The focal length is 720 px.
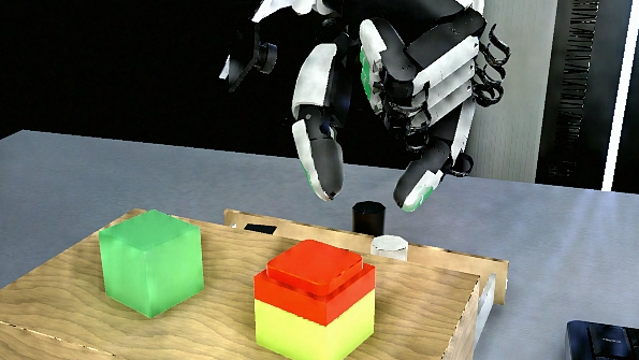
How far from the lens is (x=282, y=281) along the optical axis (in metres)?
0.253

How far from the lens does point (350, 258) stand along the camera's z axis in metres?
0.261

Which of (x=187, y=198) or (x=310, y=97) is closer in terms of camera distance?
(x=310, y=97)

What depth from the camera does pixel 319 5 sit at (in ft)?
1.612

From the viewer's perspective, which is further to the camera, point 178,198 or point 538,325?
point 178,198

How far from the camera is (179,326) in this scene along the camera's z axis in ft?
0.917

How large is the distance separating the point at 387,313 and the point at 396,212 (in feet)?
0.875

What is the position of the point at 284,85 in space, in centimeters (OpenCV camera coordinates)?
(-10.7, -28.4, 217.5)

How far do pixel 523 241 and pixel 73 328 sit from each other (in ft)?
1.078

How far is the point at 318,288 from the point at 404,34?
25.3 centimetres

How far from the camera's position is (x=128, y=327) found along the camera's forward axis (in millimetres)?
279

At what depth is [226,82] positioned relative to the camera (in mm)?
2157

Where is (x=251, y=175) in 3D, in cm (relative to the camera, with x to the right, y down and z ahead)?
(-5.8, -0.4, 62.3)

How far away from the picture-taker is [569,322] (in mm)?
383

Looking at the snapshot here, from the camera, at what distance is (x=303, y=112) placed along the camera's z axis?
1.542ft

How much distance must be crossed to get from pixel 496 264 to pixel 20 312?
0.251m
